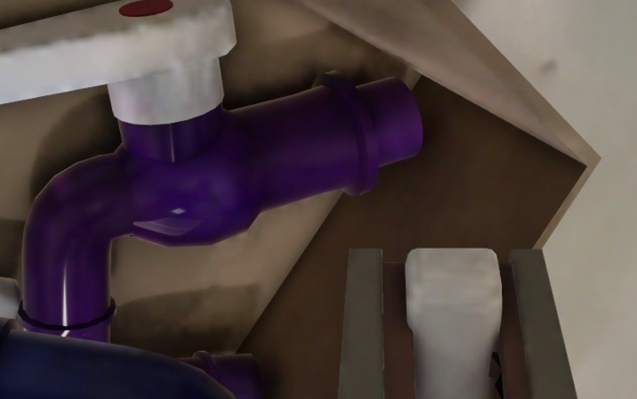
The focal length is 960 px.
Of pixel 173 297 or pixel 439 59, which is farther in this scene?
pixel 173 297

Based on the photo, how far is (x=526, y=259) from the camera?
0.334ft

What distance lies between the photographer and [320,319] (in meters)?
0.224

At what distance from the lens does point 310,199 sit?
23.2 centimetres

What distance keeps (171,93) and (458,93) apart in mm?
67

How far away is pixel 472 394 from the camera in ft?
0.329

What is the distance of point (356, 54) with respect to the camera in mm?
219

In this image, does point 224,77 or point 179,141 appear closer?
point 179,141

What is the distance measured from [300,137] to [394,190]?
3.6 cm

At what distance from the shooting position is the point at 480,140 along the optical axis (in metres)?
0.206

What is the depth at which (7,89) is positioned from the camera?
0.551 ft

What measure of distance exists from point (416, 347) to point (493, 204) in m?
0.103

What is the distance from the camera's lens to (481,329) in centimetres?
9.6

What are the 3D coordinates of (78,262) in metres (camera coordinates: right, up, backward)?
(-0.045, -0.012, -0.185)

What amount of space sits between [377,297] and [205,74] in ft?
0.302

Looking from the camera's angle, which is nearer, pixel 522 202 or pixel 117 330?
pixel 522 202

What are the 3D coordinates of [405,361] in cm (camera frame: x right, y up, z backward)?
(0.8, -1.6, -9.4)
